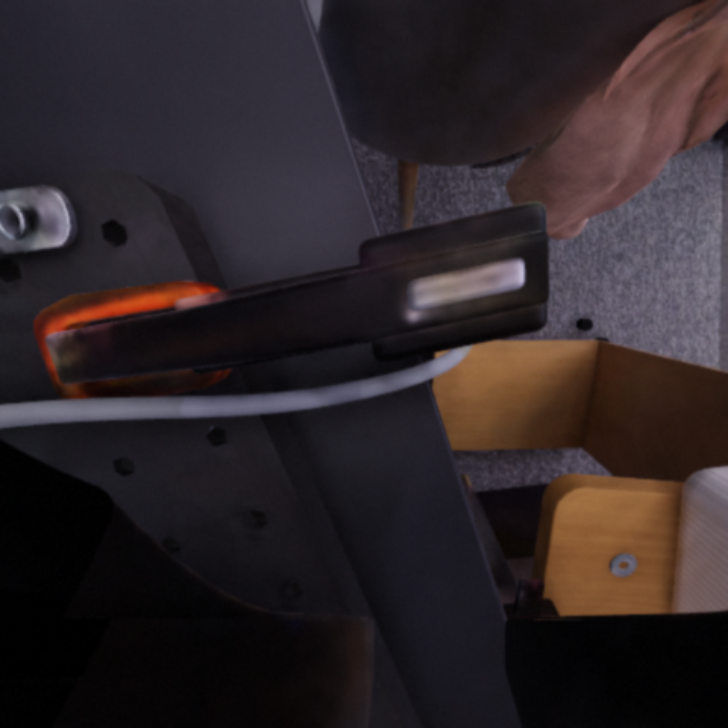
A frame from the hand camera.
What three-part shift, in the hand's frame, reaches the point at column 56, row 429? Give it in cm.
left 9.3 cm, then up 4.5 cm, then forward 1.1 cm
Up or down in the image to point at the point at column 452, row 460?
up
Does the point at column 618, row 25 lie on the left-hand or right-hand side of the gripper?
right
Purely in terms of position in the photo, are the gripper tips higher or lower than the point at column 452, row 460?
lower
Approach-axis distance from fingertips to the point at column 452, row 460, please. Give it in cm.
3.0 cm
